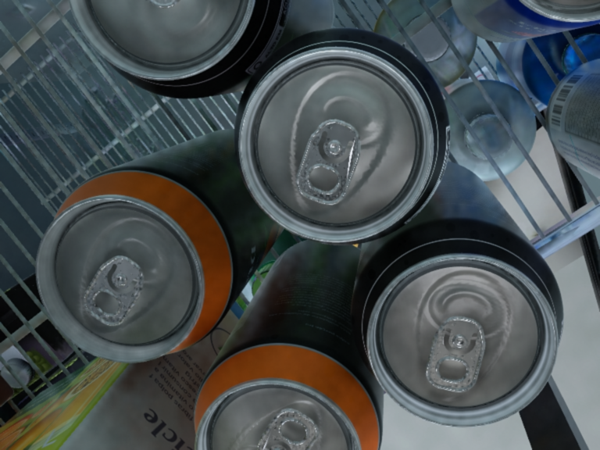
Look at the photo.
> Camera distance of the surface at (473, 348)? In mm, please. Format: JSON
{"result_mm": 186}
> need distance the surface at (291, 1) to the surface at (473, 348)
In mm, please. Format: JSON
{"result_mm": 116}
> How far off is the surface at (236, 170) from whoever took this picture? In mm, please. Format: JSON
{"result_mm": 247}
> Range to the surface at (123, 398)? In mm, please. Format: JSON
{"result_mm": 230}
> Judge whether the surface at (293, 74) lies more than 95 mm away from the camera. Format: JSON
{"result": true}
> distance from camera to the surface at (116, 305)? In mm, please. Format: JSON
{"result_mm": 200}
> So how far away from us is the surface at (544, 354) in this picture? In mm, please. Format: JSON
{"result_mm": 184}
